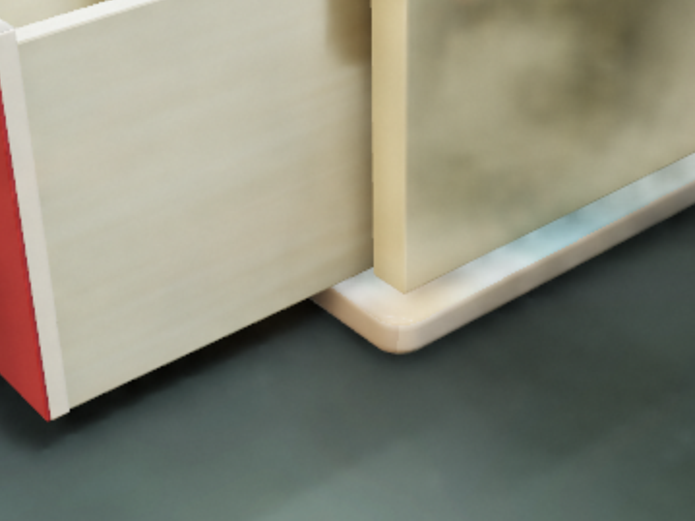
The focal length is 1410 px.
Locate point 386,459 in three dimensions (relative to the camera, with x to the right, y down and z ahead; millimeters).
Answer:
(8, 42, 300)

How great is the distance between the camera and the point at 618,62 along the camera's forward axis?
13.71 inches

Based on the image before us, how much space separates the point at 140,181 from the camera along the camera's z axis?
0.28m

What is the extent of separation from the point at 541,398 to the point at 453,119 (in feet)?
0.21

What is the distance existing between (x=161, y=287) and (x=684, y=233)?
14.9 centimetres

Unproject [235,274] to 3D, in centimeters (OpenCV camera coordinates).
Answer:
(-2.5, 0.3, 31.1)

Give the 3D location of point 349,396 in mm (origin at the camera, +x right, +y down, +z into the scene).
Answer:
(0, 30, 318)

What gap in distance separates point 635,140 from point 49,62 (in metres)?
0.17

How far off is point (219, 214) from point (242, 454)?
0.05 metres

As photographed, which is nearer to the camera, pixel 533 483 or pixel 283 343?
pixel 533 483

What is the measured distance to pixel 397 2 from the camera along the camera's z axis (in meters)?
0.29

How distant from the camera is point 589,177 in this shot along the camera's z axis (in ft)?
1.18

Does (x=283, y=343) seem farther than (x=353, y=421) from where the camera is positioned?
Yes

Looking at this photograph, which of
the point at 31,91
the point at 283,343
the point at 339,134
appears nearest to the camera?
the point at 31,91

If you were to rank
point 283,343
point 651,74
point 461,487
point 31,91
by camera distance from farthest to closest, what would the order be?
point 651,74 → point 283,343 → point 461,487 → point 31,91

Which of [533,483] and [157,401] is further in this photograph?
[157,401]

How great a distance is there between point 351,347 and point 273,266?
30 mm

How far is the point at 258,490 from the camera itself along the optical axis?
292 mm

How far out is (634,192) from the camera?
14.62 inches

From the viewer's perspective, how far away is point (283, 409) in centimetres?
31.4

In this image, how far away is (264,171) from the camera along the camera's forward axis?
303 mm

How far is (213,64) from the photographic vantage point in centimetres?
28.2

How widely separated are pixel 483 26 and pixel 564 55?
0.03 m
